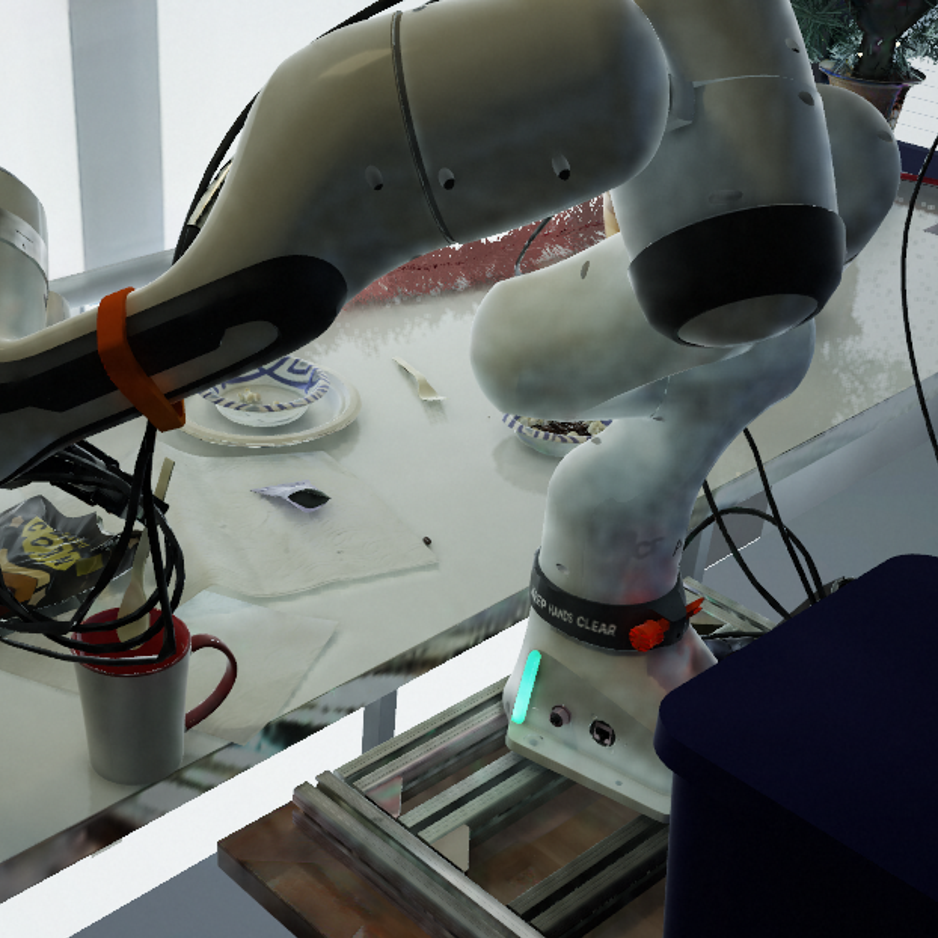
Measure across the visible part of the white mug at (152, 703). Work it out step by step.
Real size ≈ 12.6 cm
Edges: (86, 736), (236, 663)
Apparent size = √((236 − 86)² + (736 − 663)²) = 167 px
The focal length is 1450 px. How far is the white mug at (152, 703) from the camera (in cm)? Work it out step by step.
Depth = focal length × real size ÷ apparent size = 1450 × 12.6 ÷ 167 = 109.4 cm
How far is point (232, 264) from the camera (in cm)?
65.7
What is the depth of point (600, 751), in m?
1.16
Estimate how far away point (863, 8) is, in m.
2.17
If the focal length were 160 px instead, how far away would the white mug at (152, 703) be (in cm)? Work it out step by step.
Depth = focal length × real size ÷ apparent size = 160 × 12.6 ÷ 167 = 12.1 cm
